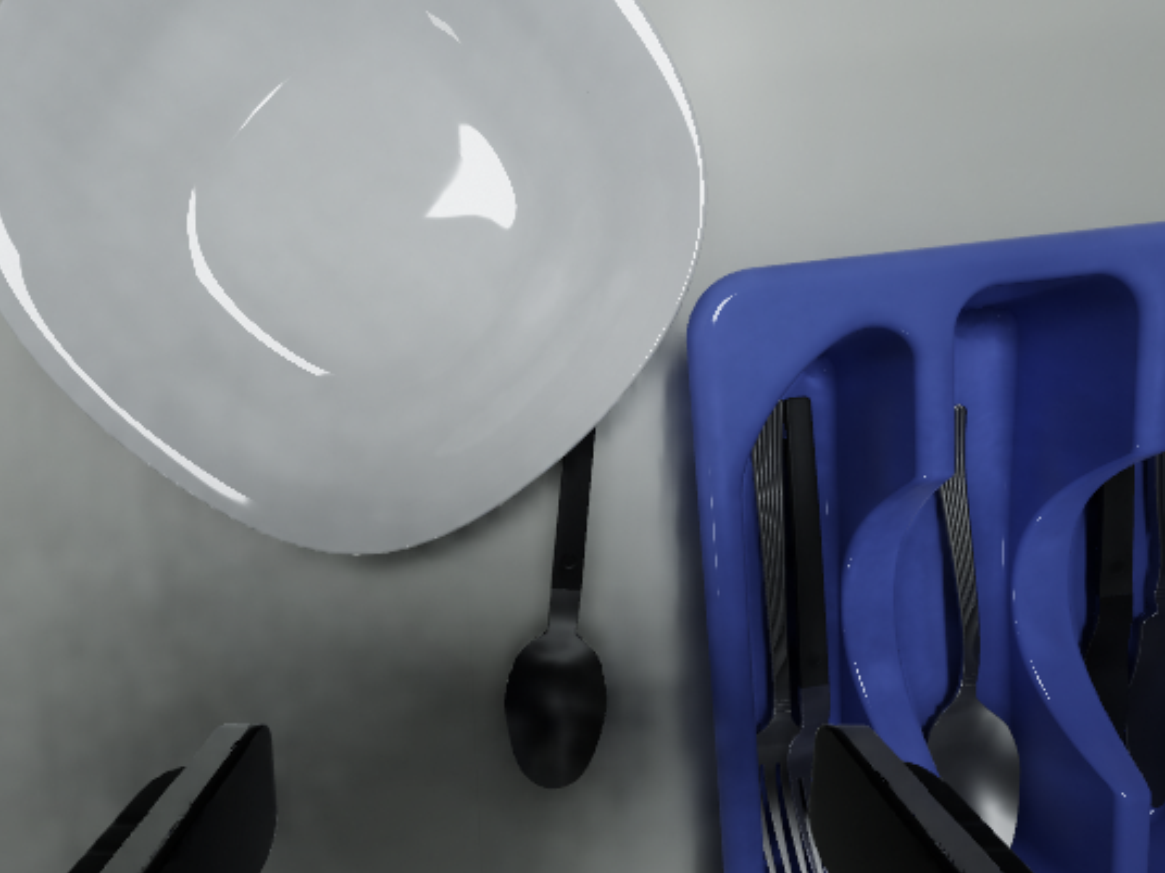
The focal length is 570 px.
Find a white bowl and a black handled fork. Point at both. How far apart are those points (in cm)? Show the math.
White bowl: at (248, 300), depth ≈ 20.9 cm
Black handled fork: at (809, 633), depth ≈ 22.1 cm
Difference across the image ≈ 24.7 cm
Depth difference = 22.1 - 20.9 = 1.2 cm
Distance = sqrt(difference across the image^2 + depth difference^2) = sqrt(24.7^2 + 1.2^2) = 24.7 cm
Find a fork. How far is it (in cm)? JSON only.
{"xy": [761, 452], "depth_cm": 21.7}
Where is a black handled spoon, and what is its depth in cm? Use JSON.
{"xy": [550, 711], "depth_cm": 23.2}
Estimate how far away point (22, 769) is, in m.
0.24
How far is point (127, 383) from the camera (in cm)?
18.6
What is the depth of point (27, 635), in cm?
23.1
